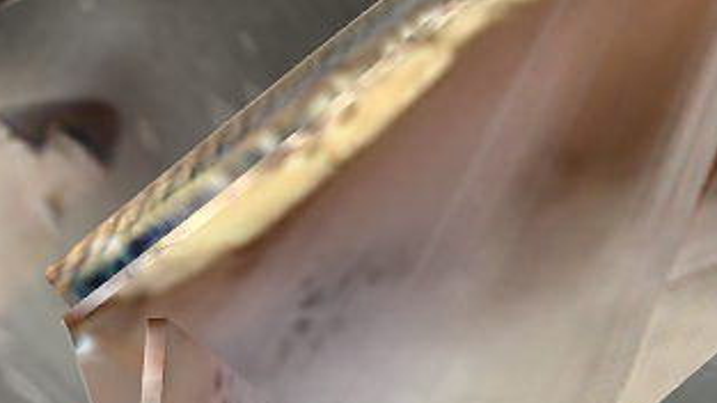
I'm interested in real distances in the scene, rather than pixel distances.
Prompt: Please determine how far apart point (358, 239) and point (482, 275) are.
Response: approx 3.3 centimeters

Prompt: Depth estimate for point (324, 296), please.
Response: 28.5 centimeters.

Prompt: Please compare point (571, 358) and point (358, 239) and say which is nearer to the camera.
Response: Point (358, 239) is in front.

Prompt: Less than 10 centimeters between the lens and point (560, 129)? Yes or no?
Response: no

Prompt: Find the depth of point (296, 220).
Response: That's 27.4 centimeters.

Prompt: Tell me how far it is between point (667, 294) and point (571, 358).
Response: Roughly 2.6 centimeters.

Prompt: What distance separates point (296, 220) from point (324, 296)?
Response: I'd say 1.8 centimeters.

